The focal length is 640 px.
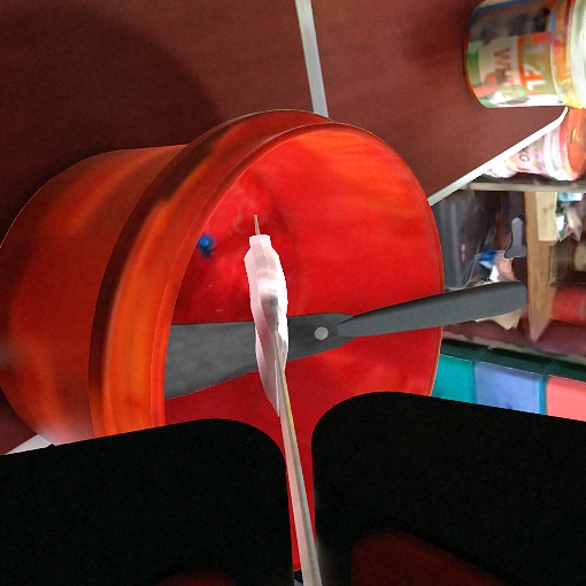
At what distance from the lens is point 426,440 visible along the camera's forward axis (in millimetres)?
98

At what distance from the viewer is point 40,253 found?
0.323m

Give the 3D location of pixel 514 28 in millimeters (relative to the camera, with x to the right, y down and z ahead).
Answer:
(231, -276, 666)

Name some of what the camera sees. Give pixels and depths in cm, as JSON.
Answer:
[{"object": "stirring stick", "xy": [274, 302], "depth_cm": 20.9}, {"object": "dark grey spatula", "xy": [492, 300], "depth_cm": 39.1}]

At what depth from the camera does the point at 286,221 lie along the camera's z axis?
45.1cm

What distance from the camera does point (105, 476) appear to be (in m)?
0.095

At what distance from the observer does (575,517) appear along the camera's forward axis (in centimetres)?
8.4

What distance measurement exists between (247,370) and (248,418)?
0.307ft

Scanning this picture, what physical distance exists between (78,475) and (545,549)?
0.214ft

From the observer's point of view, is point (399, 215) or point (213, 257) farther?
point (213, 257)

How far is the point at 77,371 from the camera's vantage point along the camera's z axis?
28.7 cm

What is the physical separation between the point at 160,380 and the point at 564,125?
4.791 ft

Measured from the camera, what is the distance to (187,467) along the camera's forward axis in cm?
9.5

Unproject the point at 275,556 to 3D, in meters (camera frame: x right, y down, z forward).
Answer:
(-0.003, 0.038, 0.092)

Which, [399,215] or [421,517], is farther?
[399,215]

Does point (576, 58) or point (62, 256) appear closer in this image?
point (62, 256)

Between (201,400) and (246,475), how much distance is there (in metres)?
0.362

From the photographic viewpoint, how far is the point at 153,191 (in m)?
0.261
